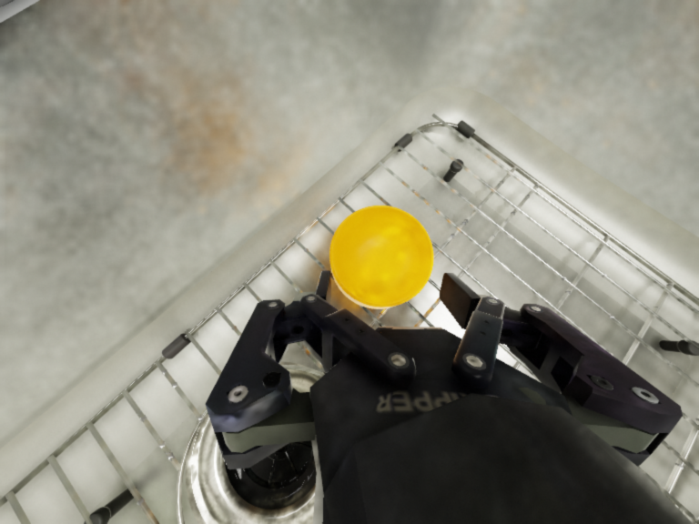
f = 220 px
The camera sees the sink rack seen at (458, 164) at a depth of 210 mm.
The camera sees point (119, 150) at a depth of 80 mm.
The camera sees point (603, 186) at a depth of 198 mm.
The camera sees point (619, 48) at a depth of 144 mm.
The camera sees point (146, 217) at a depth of 103 mm.
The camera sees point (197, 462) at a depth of 171 mm.
